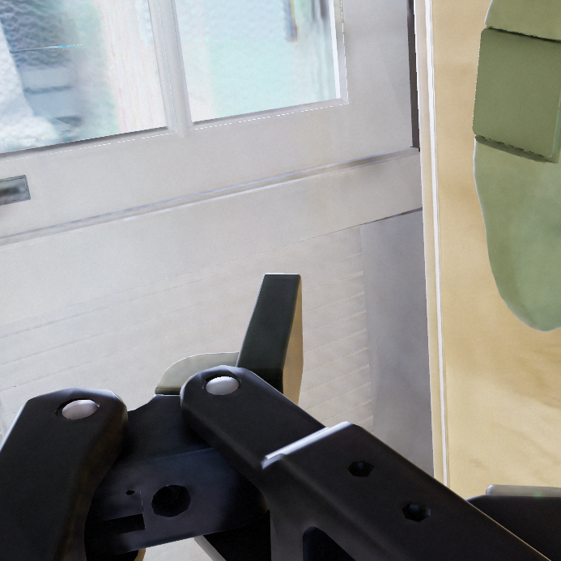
**Question:** Can you tell how far the point at 430,27 is from the camera (cm)?
**Answer:** 31.7 centimetres

**Question:** Can you tell how far the point at 516,78 is from the camera (cm)?
**Answer:** 22.3 centimetres

**Question:** Where does the point at 516,78 sit laterally compared with the fingertips (cm)?
**Answer:** right 1.0 centimetres

**Question:** Determine the vertical component, in the gripper camera image, of the point at 516,78's offset from the gripper's pointing line. Report lengths in cm.
**Answer:** up 2.9 centimetres

**Question:** In tool terms, how much left/right and up/down until the tool tip points at the point at 430,27 (cm)?
**Answer:** left 0.7 centimetres / up 2.7 centimetres

